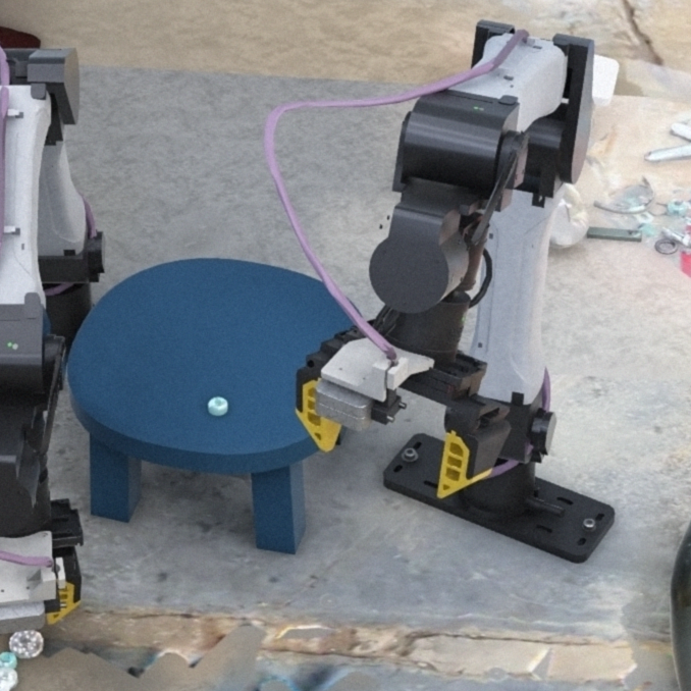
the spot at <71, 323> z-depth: 257 cm
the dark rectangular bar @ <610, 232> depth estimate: 272 cm
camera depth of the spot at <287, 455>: 230 cm
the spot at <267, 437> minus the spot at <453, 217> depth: 37 cm
